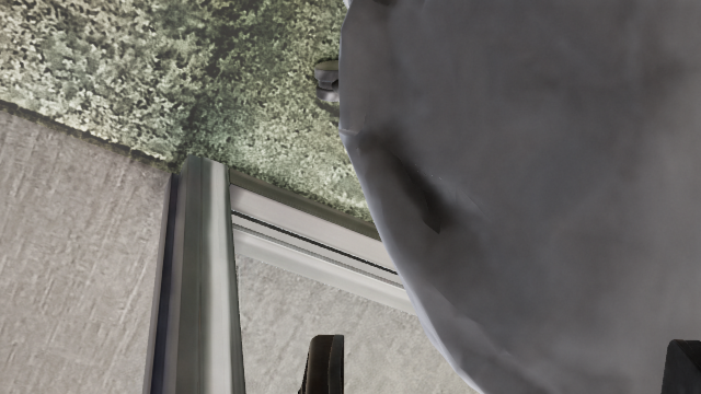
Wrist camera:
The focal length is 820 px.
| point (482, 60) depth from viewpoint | 21.1 centimetres |
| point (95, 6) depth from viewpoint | 125.8 centimetres |
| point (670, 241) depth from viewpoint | 17.9 centimetres |
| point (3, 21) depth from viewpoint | 124.5 centimetres |
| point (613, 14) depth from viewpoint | 16.7 centimetres |
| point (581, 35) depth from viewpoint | 17.6 centimetres |
